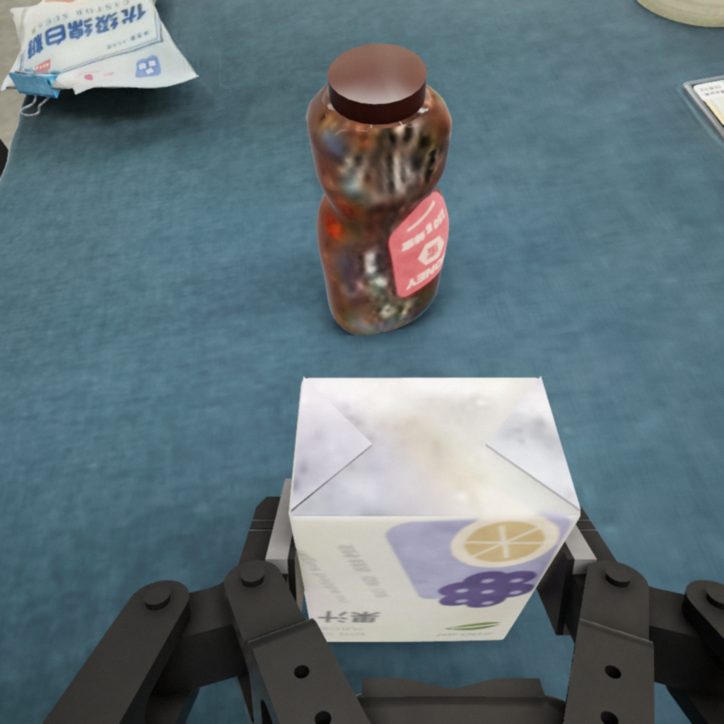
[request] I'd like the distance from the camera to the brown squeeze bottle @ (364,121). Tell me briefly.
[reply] 20.0cm.
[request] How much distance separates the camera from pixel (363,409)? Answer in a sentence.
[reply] It's roughly 13.3cm from the lens.
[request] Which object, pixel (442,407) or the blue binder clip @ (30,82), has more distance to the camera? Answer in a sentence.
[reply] The blue binder clip @ (30,82), it's more distant.
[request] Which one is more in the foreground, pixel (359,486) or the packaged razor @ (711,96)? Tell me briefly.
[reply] Pixel (359,486).
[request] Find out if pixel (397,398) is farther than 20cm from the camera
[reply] Nope
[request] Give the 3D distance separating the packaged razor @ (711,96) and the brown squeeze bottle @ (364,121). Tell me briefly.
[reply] About 33.2cm, straight-line.
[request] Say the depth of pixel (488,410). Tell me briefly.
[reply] 13.3cm.
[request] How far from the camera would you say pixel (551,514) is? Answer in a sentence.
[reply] That's 11.5cm.
